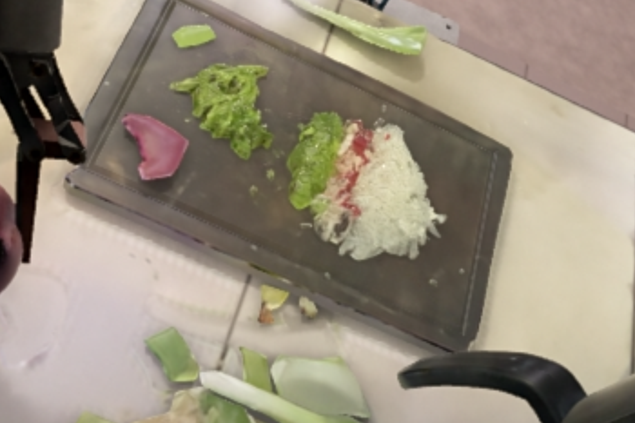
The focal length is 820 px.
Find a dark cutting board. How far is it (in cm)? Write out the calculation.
Pixel: (247, 236)
Opposite edges: (101, 79), (493, 253)
Apparent size = √((493 - 101)² + (253 - 79)²) = 429 px
Physical size ≈ 32.2 cm
Distance = focal length · physical size / apparent size = 820 · 32.2 / 429 = 61.5 cm
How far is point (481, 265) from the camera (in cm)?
62.9
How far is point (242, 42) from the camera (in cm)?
64.4
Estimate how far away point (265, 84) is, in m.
0.634
